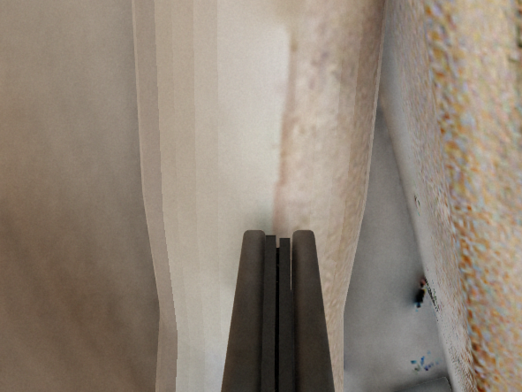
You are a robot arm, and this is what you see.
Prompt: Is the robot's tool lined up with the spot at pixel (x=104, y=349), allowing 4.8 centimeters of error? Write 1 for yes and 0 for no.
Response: 0

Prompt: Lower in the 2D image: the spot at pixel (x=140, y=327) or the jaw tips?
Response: The spot at pixel (x=140, y=327)

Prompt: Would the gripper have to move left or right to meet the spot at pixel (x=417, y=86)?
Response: Right

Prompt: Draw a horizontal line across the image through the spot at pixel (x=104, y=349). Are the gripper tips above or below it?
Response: Above

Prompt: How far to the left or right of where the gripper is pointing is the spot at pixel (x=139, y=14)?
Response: Left 2.9 centimeters

